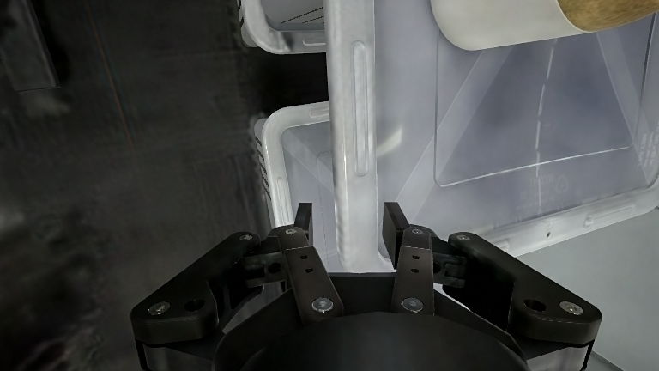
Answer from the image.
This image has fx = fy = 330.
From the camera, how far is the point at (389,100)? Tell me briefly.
It's 0.239 meters away.

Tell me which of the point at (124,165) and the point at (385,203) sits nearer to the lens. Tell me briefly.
The point at (385,203), I think.

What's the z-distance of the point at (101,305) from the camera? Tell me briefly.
Estimated at 0.800 meters.

